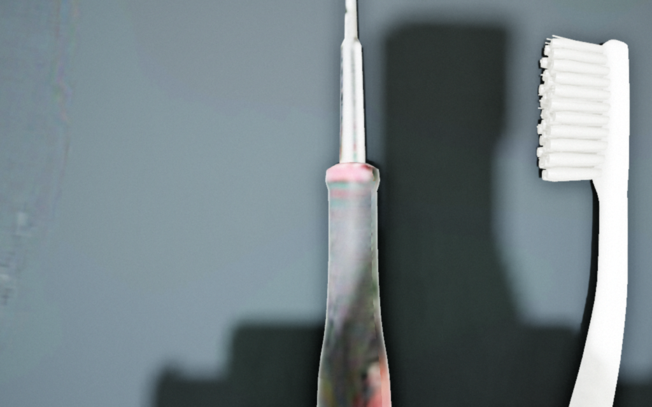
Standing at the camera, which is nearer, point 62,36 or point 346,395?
point 346,395

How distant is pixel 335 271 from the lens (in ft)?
0.434

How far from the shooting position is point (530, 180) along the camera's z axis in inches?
5.65

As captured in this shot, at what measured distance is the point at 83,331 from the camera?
0.141 metres

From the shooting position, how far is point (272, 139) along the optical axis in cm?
14.5

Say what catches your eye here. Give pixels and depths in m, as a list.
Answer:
- small precision screwdriver [339,376]: 0.127 m

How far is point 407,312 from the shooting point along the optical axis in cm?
14.1

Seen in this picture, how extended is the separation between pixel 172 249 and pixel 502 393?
0.073 metres

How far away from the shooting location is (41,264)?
0.142 metres

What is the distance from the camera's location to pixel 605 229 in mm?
134

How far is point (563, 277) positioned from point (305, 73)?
0.068m

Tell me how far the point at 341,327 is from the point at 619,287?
0.053 metres

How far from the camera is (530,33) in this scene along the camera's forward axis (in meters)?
0.147

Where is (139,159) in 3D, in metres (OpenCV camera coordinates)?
(-0.039, -0.009, 0.144)

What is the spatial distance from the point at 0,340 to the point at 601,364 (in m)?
0.118

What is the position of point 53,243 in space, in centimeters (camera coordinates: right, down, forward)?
(-5.6, 0.8, 14.3)

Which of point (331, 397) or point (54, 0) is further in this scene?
point (54, 0)
